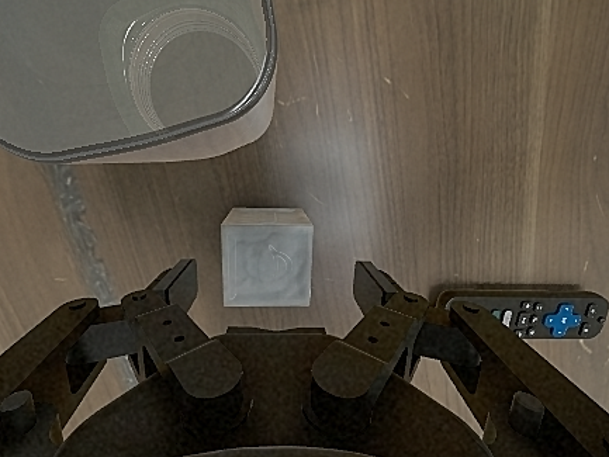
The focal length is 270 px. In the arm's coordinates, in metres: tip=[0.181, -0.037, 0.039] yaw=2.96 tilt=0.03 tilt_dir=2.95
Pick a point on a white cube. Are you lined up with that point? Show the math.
White cube: pixel (280, 246)
Spot straight below the gripper: (275, 265)
Error right in the picture ≈ 0.003 m
Error up in the picture ≈ 0.012 m
Picture right, in the arm's axes = (cos(yaw), sin(yaw)) = (cos(2.96), sin(2.96)) = (-0.984, 0.181)
Picture up, in the arm's axes = (-sin(yaw), cos(yaw)) = (-0.181, -0.984)
Move = error right × picture right + error up × picture up = 0.003 × (-0.984, 0.181) + 0.012 × (-0.181, -0.984) = (-0.005, -0.011) m
Target = tip + move = (0.181, -0.037) + (-0.005, -0.011) = (0.176, -0.048) m
Length of the move = √((-0.005)² + (-0.011)²) = 0.012 m
Lined up (within 0.02 m)? 0.012 < 0.02, so yes
